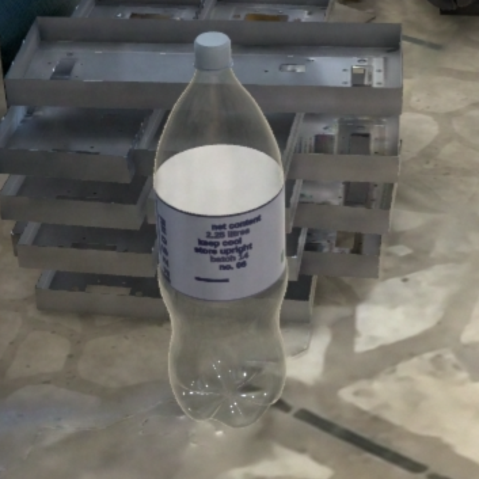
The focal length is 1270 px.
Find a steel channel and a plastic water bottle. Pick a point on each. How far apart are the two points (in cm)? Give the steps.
Steel channel: pixel (141, 48), depth ≈ 131.1 cm
Plastic water bottle: pixel (209, 181), depth ≈ 97.3 cm
Gap across the image ≈ 16.9 cm
Depth gap = 131.1 − 97.3 = 33.8 cm
Total distance = √(gap across the image² + depth gap²) = √(16.9² + 33.8²) = 37.8 cm
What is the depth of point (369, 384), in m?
1.184
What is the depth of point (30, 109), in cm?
127.2
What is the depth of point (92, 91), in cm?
120.2
